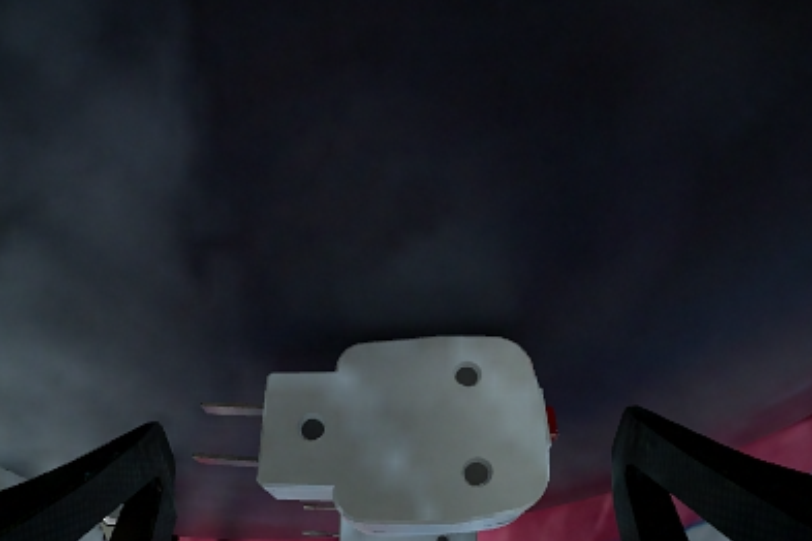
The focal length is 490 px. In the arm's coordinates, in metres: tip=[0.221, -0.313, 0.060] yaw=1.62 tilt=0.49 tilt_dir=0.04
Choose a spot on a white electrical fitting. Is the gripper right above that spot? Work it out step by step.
White electrical fitting: at (436, 407)
Going straight down, the gripper lands at: (387, 332)
Error right in the picture: about 0.010 m
Error up in the picture: about -0.001 m
Picture right, in the arm's axes = (cos(yaw), sin(yaw)) = (cos(1.62), sin(1.62)) = (-0.049, 0.999)
Picture up, in the arm's axes = (-sin(yaw), cos(yaw)) = (-0.999, -0.049)
Move = error right * picture right + error up * picture up = 0.010 * (-0.049, 0.999) + (-0.001) * (-0.999, -0.049) = (0.001, 0.010) m
New position = tip + move = (0.221, -0.313) + (0.001, 0.010) = (0.222, -0.303) m
Distance to move = sqrt(0.001^2 + 0.010^2) = 0.010 m
Lined up (within 0.02 m)? 0.010 < 0.02, so yes
